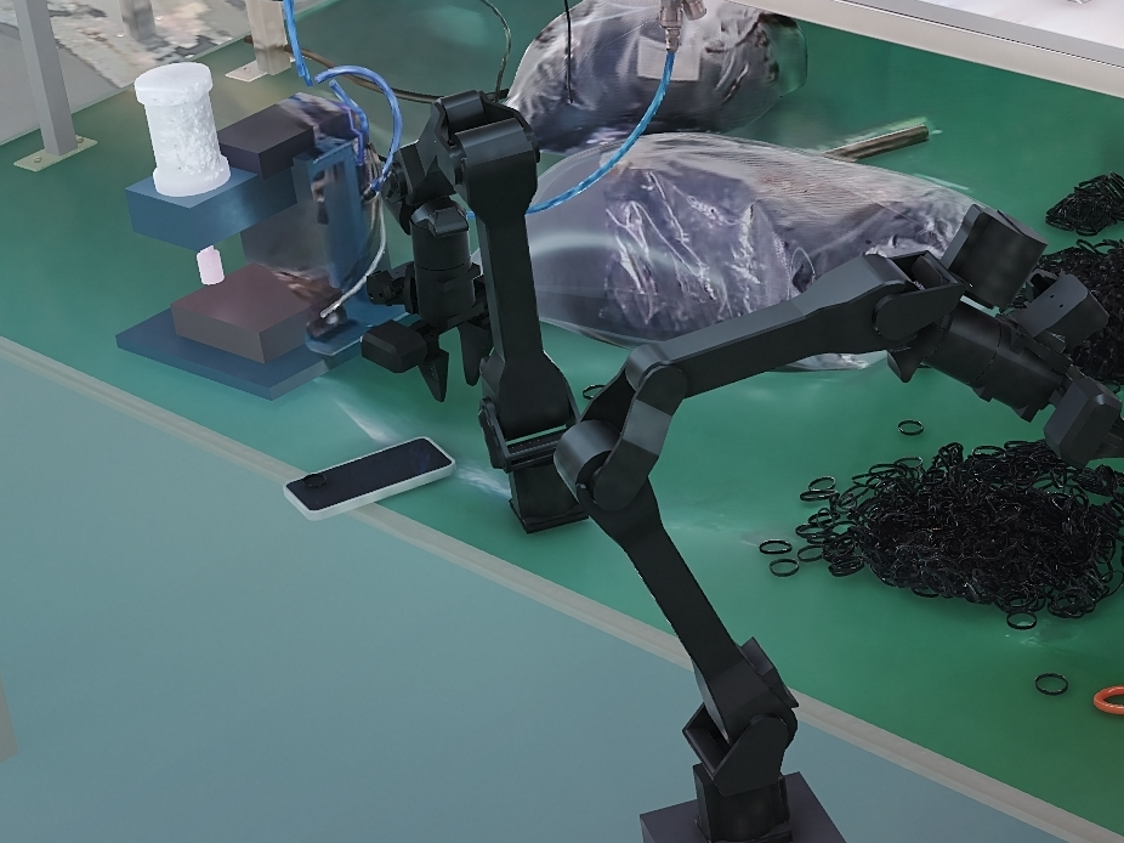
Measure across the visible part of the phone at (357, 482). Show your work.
Physical span ~ 16.4 cm
Opposite edges: (293, 504), (446, 452)
Span in the image = sqrt((446 - 293)**2 + (504 - 452)**2) = 162 px
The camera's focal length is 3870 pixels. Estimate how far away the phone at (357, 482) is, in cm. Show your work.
Distance from the camera = focal length * physical span / span in the image = 3870 * 16.4 / 162 = 391.8 cm
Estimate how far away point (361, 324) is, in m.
4.096
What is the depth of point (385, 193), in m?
3.803
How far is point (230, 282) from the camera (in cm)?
416.0
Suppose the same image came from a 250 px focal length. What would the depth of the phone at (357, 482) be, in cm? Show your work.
Distance from the camera = focal length * physical span / span in the image = 250 * 16.4 / 162 = 25.3 cm
